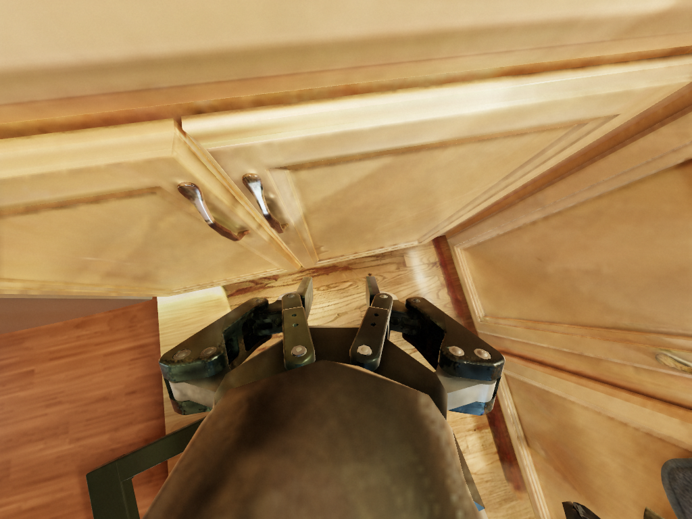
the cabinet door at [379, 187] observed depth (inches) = 10.8
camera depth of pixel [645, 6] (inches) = 4.6
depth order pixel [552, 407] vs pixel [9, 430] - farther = pixel [9, 430]
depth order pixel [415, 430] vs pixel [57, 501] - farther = pixel [57, 501]
